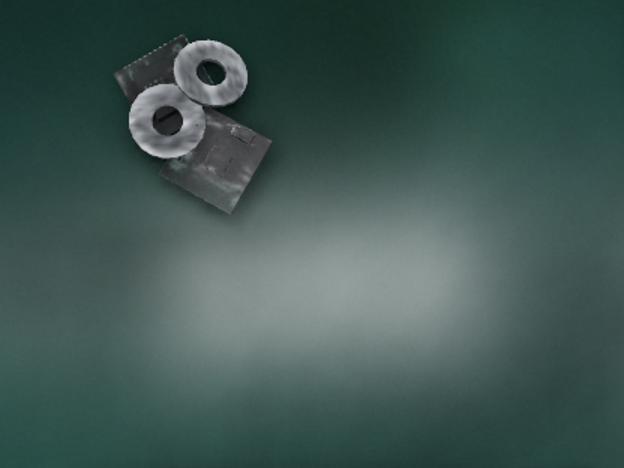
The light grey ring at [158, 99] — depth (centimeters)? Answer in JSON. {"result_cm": 23.1}
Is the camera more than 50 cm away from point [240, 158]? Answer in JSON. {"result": false}
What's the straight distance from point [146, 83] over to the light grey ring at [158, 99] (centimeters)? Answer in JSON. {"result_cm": 1.1}
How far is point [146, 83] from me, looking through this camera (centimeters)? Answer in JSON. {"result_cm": 23.5}
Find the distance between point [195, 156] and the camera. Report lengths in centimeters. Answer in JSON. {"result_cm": 23.5}
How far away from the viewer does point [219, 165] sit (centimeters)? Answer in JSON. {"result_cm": 23.4}
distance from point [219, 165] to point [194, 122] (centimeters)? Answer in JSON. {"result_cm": 2.3}
